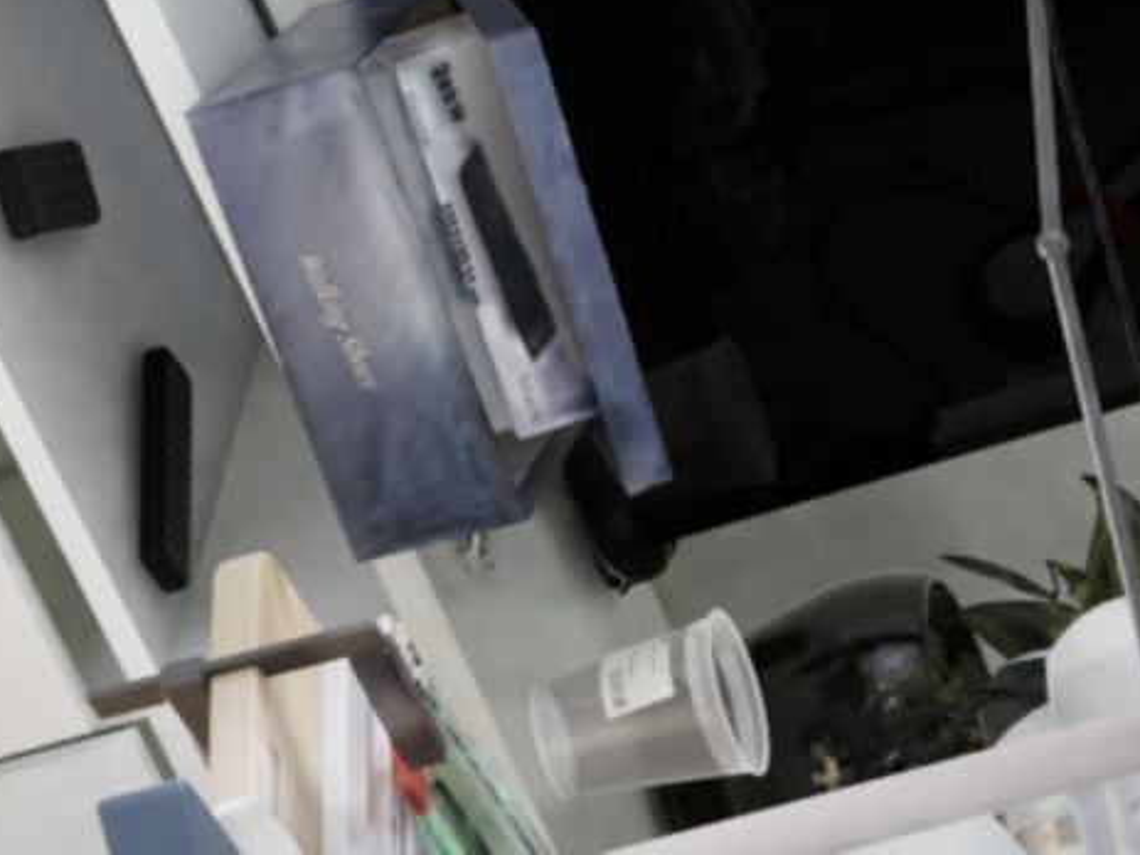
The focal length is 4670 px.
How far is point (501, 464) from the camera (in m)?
2.88
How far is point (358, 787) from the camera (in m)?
2.39
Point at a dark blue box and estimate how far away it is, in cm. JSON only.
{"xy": [318, 294], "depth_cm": 287.7}
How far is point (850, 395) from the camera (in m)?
3.27
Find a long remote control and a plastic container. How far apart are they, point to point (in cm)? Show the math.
Long remote control: at (171, 459), depth ≈ 318.5 cm
Plastic container: at (643, 730), depth ≈ 313.1 cm
Offset across the image ≈ 36.7 cm
Depth offset = 318.5 − 313.1 = 5.4 cm
Total distance = √(offset across the image² + depth offset²) = √(36.7² + 5.4²) = 37.1 cm
